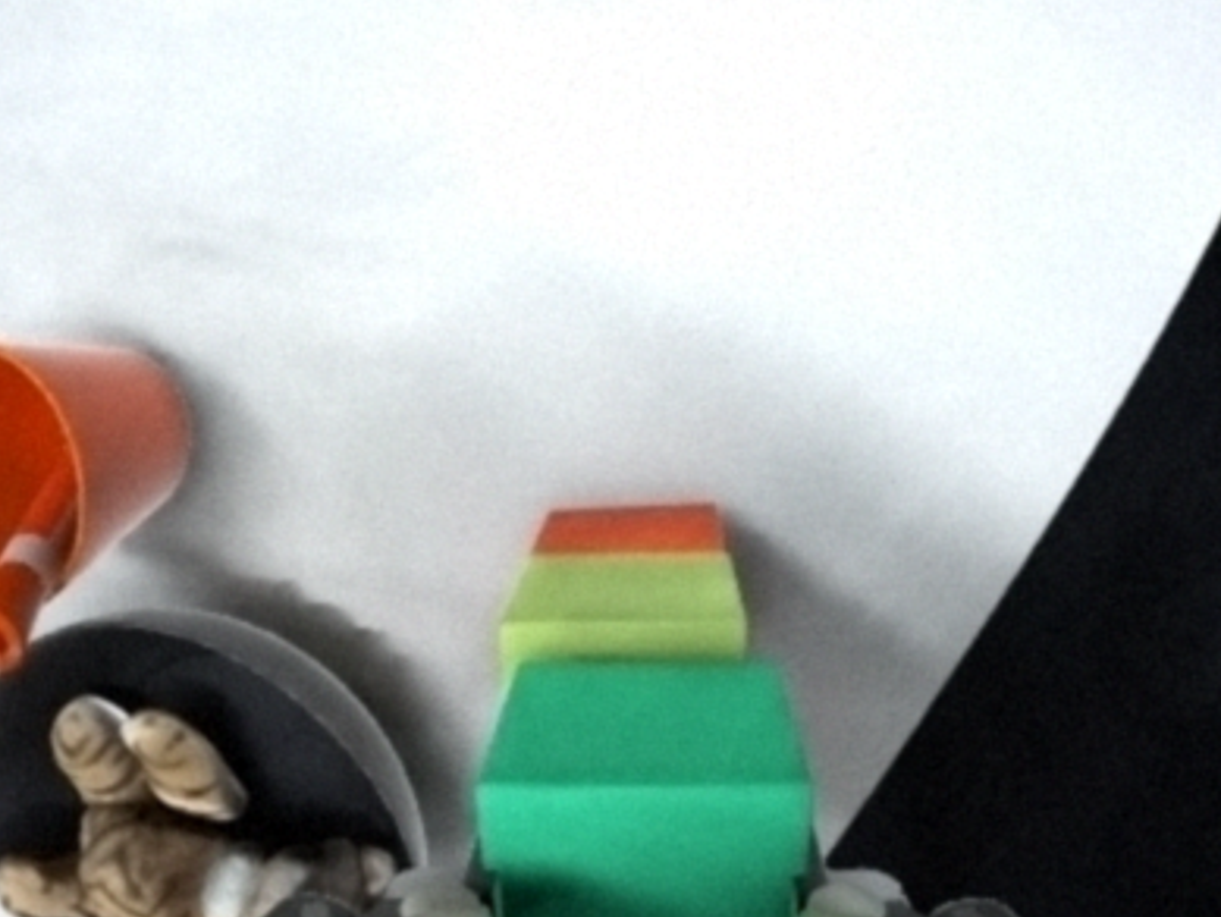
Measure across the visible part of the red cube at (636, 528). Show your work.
Actual size ≈ 5.2 cm
Edges: (540, 530), (721, 527)
Size in pixels = √((721 − 540)² + (530 − 527)²) = 181 px
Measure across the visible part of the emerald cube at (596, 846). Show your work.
Actual size ≈ 5.3 cm
Edges: (480, 845), (809, 849)
Size in pixels = √((809 − 480)² + (849 − 845)²) = 329 px
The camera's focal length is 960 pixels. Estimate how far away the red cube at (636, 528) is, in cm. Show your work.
Distance = focal length × actual size / size in pixels = 960 × 5.2 / 181 = 27.6 cm
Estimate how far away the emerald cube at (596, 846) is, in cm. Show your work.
Distance = focal length × actual size / size in pixels = 960 × 5.3 / 329 = 15.5 cm
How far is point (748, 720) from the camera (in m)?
0.17
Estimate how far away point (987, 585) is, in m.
0.31
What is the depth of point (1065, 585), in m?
0.38
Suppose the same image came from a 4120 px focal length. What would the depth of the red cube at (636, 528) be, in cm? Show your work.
Distance = focal length × actual size / size in pixels = 4120 × 5.2 / 181 = 118.4 cm
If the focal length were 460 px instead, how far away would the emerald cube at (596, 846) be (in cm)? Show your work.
Distance = focal length × actual size / size in pixels = 460 × 5.3 / 329 = 7.4 cm
